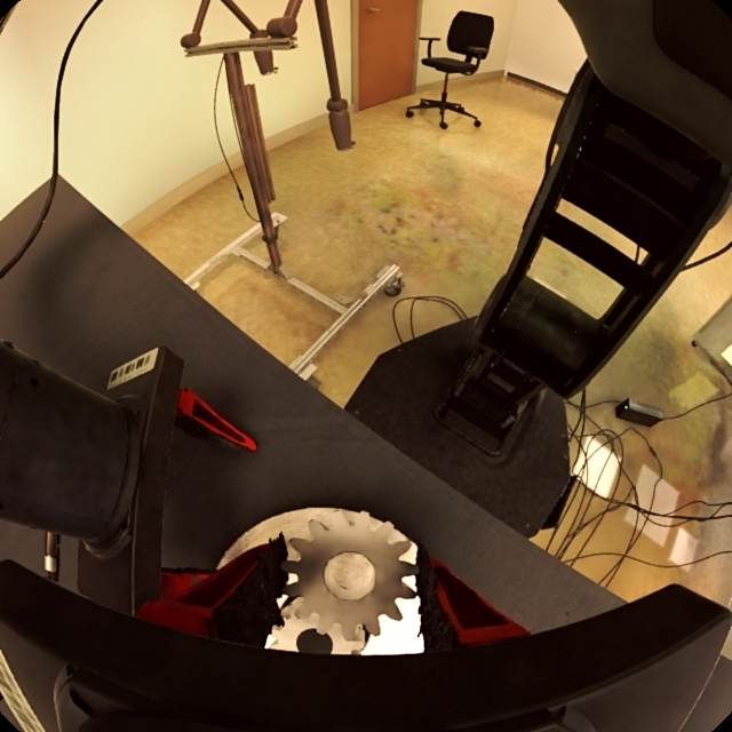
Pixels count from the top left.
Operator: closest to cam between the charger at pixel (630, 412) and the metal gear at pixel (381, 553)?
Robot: The metal gear
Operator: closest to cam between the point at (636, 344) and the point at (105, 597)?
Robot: The point at (105, 597)
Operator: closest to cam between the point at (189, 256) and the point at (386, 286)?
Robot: The point at (386, 286)
